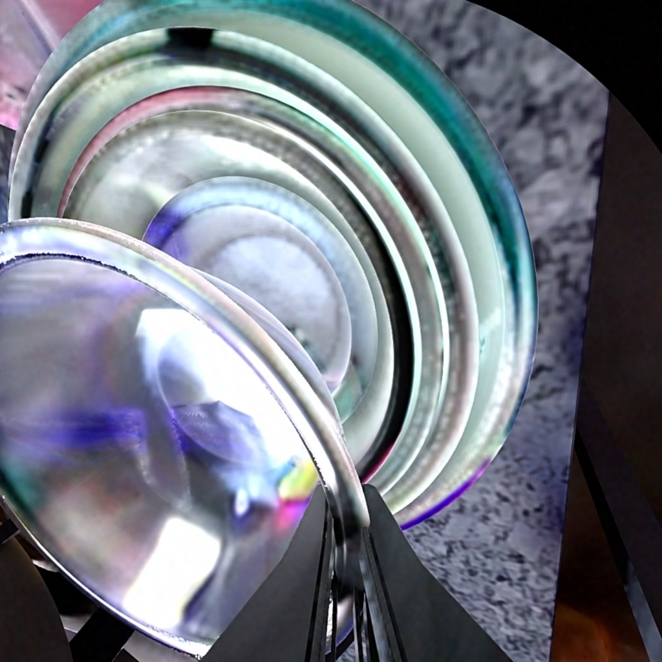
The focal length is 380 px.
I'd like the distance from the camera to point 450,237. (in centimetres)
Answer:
roughly 12.3 centimetres
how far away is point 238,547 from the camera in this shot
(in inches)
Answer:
roughly 5.9 inches
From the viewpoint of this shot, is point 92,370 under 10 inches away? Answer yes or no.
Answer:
yes
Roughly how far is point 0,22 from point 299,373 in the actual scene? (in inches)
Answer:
roughly 9.4 inches
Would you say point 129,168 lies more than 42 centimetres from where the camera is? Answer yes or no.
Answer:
no
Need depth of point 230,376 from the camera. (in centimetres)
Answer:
roughly 14.2 centimetres
